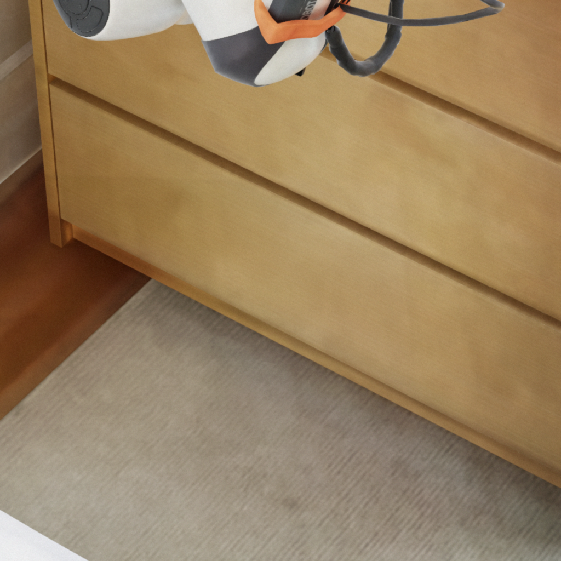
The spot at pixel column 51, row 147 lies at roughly 2.69 metres from the camera.
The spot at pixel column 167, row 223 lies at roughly 2.65 metres from the camera.
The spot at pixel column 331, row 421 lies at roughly 2.67 metres from the camera.
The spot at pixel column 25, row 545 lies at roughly 1.66 metres from the camera.
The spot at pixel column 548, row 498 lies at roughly 2.60 metres from the camera.
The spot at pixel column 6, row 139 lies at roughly 2.86 metres from the camera.
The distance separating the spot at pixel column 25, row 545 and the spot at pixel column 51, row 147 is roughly 1.09 metres.
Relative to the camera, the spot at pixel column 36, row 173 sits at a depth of 2.91 metres.
